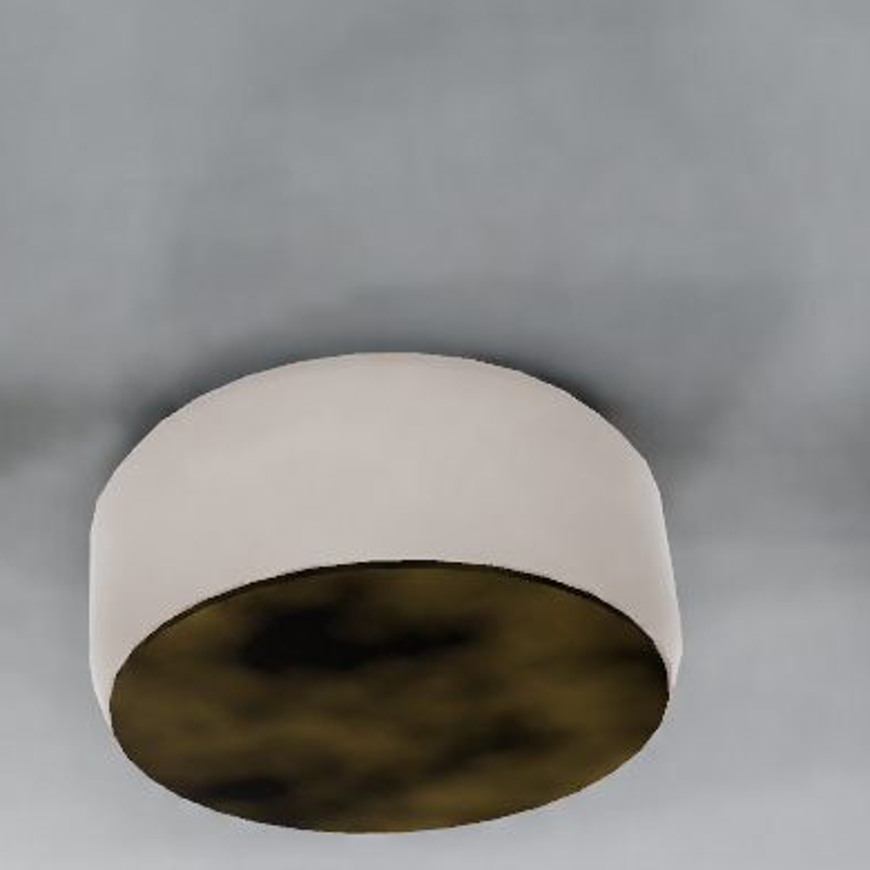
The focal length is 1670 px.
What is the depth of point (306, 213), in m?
0.09
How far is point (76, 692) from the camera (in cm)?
12.6
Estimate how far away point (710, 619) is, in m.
0.12
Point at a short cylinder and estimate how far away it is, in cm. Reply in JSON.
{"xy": [407, 681], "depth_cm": 9.6}
